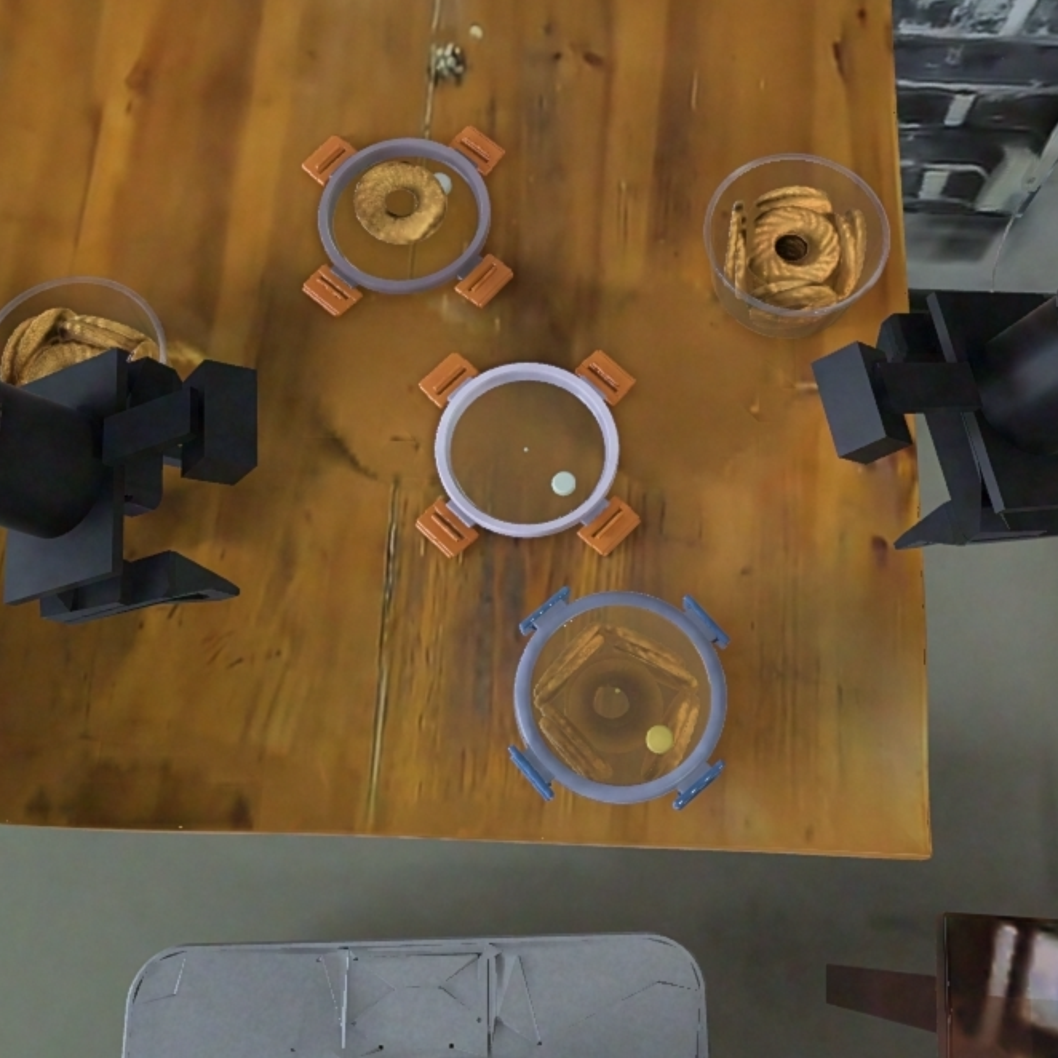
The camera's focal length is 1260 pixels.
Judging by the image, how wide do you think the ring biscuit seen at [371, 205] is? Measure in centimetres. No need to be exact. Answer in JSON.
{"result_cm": 6}
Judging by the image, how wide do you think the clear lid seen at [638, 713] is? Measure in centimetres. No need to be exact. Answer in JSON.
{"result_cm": 12}
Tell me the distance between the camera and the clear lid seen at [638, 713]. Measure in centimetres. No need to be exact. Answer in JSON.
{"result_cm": 70}
